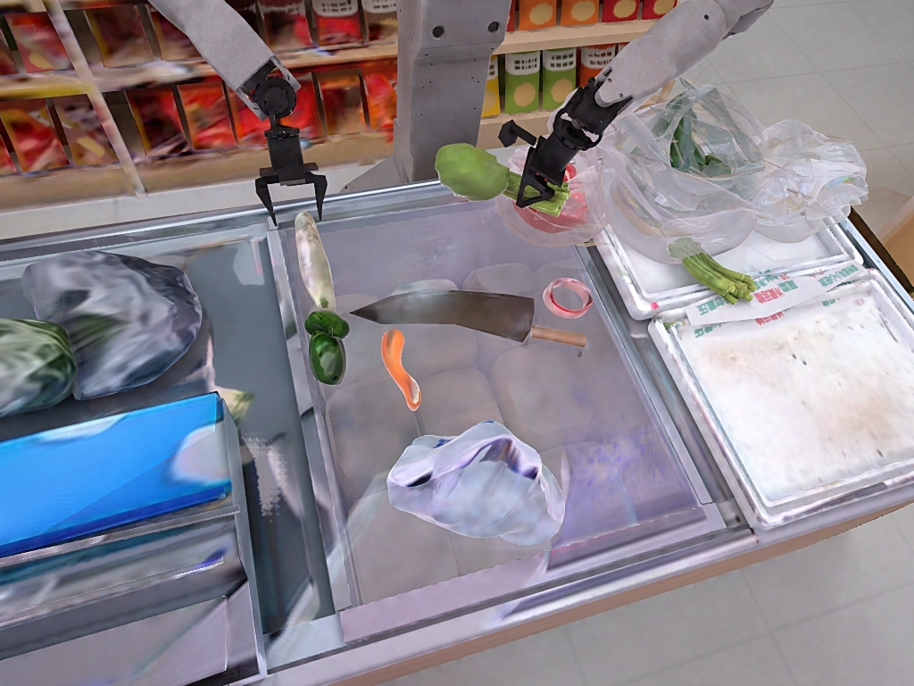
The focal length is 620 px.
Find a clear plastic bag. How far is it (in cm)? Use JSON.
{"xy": [677, 204], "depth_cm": 128.0}
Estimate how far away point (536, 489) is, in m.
0.972
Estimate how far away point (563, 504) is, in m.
1.073
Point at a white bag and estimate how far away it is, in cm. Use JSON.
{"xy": [476, 495], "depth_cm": 93.6}
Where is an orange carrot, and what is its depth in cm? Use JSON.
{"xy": [390, 340], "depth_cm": 120.9}
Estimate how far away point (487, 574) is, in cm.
104.5
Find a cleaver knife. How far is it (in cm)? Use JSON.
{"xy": [512, 310], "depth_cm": 133.4}
